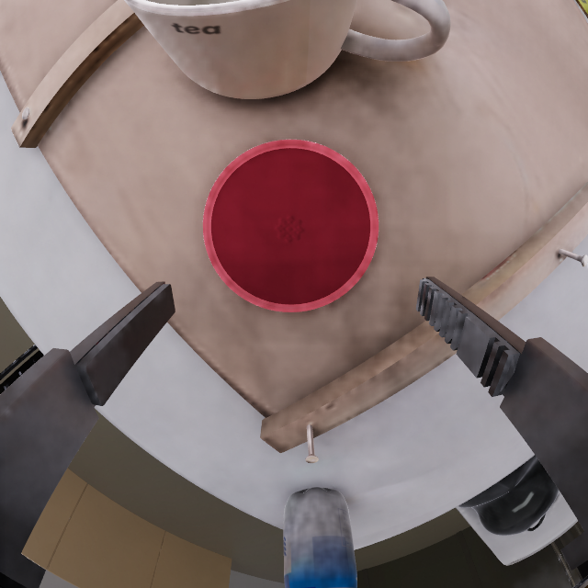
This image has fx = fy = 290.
[request] Which is the far one, the red disc @ column 308, row 218 or the plastic drink bottle @ column 319, row 530?
[reply] The plastic drink bottle.
[request] Compute the norm of the vector from the red disc @ column 308, row 218 to the plastic drink bottle @ column 319, row 530.
[reply] 24.3 centimeters.
[request] What depth does the camera see the point at column 100, row 183 at?
[reply] 13.3 centimeters.
[request] Quick check: how far is the point at column 423, row 336 from the point at column 147, row 178?
[reply] 18.1 centimeters.
[request] i need the depth for the point at column 198, row 193
[reply] 13.8 centimeters.
